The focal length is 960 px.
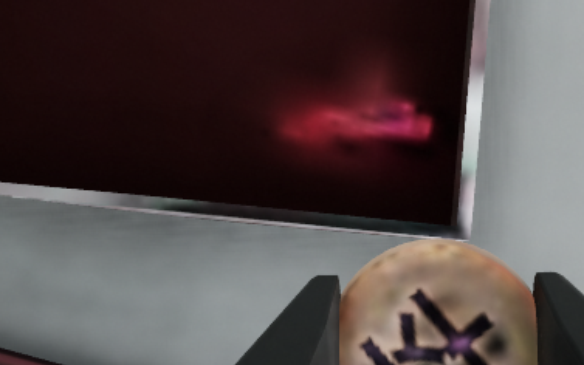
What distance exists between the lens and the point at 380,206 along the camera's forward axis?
0.589 feet

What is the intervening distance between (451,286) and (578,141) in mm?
75

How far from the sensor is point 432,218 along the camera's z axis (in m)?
0.178

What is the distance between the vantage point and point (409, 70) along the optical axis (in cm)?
17.8

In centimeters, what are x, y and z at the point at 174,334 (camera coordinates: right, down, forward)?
(-2.2, 2.9, 18.6)

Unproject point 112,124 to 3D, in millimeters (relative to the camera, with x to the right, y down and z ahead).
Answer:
(-34, -11, 185)

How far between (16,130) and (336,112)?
0.201 feet

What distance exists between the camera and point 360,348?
11.3 centimetres

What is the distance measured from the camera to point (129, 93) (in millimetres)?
185

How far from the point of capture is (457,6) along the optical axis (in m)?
0.176

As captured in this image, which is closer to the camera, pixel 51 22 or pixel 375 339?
pixel 375 339

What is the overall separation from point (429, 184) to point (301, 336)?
89 mm

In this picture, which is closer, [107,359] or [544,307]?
[544,307]

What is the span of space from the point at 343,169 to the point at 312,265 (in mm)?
19

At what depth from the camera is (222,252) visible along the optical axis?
184mm

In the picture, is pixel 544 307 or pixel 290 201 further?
pixel 290 201

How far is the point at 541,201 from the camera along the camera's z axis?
0.577 ft

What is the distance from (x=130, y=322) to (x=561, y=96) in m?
0.092

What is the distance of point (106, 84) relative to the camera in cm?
18.5

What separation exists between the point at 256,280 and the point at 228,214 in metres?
0.025

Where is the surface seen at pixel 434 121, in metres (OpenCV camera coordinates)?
(0.027, -0.011, 0.177)
